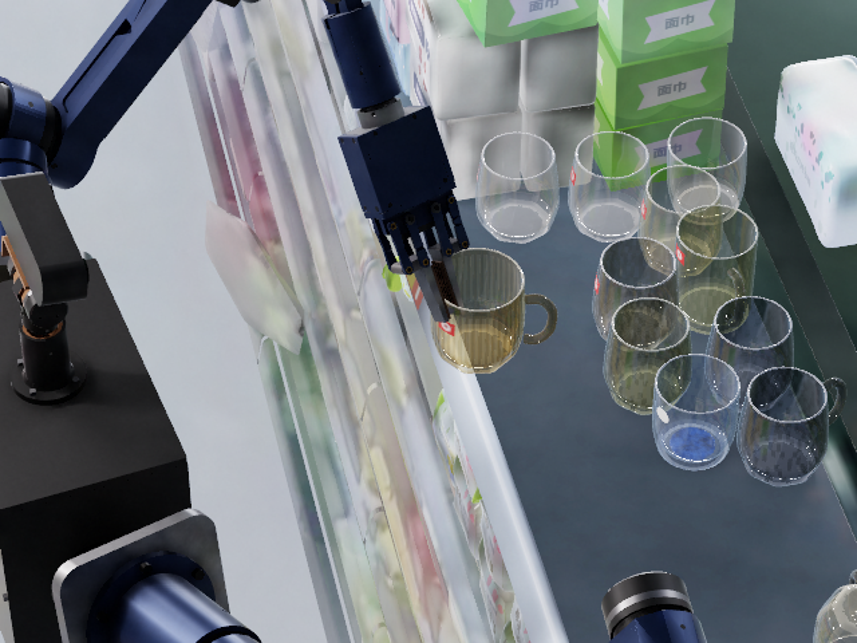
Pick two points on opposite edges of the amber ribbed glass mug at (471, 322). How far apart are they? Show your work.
Actual size ≈ 10.9 cm
Edges: (439, 353), (523, 275)
Size in the image = sqrt((523 - 439)^2 + (353 - 275)^2) = 115 px
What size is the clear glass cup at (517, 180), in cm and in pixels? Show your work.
Actual size ≈ 11.2 cm
Edges: (517, 132), (517, 242)
Size in the image = 242 - 132 = 110 px
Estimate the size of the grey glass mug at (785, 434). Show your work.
Actual size ≈ 11.1 cm
Edges: (772, 484), (803, 370)
Size in the image = sqrt((803 - 772)^2 + (484 - 370)^2) = 118 px
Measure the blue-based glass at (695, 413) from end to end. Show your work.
Actual size ≈ 11.0 cm
Edges: (691, 469), (700, 353)
Size in the image = sqrt((700 - 691)^2 + (469 - 353)^2) = 116 px
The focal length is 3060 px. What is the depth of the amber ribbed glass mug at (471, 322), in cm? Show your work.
Depth = focal length * actual size / size in the image = 3060 * 10.9 / 115 = 290.0 cm
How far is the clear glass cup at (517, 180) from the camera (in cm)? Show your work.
Depth = focal length * actual size / size in the image = 3060 * 11.2 / 110 = 311.6 cm
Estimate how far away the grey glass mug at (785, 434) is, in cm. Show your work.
Depth = focal length * actual size / size in the image = 3060 * 11.1 / 118 = 287.8 cm
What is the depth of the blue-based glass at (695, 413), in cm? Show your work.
Depth = focal length * actual size / size in the image = 3060 * 11.0 / 116 = 290.2 cm
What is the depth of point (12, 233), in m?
2.75
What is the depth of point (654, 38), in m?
3.08
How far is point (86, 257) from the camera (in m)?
3.03
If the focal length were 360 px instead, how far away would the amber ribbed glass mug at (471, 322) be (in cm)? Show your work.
Depth = focal length * actual size / size in the image = 360 * 10.9 / 115 = 34.1 cm
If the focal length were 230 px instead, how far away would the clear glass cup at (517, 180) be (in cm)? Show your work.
Depth = focal length * actual size / size in the image = 230 * 11.2 / 110 = 23.4 cm
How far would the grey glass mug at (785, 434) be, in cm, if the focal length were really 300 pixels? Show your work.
Depth = focal length * actual size / size in the image = 300 * 11.1 / 118 = 28.2 cm
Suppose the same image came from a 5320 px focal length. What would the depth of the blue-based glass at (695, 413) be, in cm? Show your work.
Depth = focal length * actual size / size in the image = 5320 * 11.0 / 116 = 504.5 cm
